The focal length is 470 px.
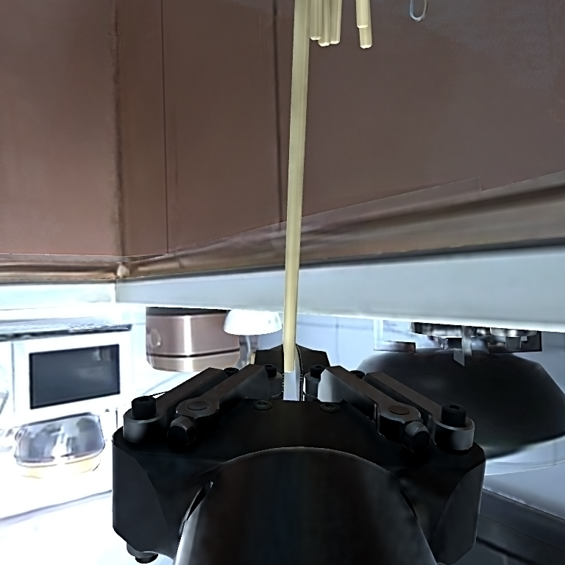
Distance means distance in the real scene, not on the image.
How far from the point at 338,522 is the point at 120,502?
0.217ft

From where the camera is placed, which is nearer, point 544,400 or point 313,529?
point 313,529

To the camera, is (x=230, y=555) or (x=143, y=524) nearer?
(x=230, y=555)

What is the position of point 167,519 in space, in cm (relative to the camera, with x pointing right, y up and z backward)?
(-2.5, -5.1, -10.0)

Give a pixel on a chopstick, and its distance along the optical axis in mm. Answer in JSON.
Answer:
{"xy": [298, 101], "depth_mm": 189}

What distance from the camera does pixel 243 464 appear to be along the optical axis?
0.088 meters

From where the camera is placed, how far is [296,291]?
0.217m

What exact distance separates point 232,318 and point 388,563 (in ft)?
3.678

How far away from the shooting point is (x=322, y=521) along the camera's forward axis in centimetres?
6.9

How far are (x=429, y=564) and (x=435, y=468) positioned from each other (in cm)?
3.9

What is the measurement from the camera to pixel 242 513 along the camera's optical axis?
7.4 centimetres

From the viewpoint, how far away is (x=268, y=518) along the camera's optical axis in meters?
0.070

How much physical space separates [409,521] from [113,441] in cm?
7.0

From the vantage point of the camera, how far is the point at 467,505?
4.33 inches

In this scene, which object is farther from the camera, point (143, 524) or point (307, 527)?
point (143, 524)

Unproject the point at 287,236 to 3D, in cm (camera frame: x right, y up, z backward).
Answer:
(0.2, 2.0, -20.8)

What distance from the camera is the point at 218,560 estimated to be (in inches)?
2.59

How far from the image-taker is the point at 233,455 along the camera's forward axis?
108 millimetres
